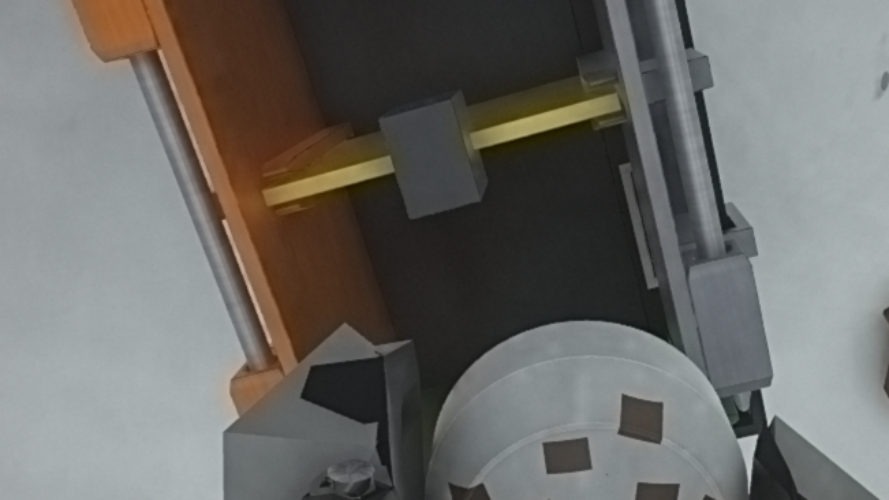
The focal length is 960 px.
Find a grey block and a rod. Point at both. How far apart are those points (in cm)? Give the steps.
Grey block: pixel (448, 160), depth ≈ 20.0 cm
Rod: pixel (695, 175), depth ≈ 20.1 cm
Offset in the image plane ≈ 5.2 cm
Depth offset = 20.1 − 20.0 = 0.1 cm
Total distance = √(offset in the image plane² + depth offset²) = √(5.2² + 0.1²) = 5.2 cm
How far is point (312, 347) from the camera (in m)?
0.227
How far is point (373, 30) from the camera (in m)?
0.270
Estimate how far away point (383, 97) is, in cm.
27.7
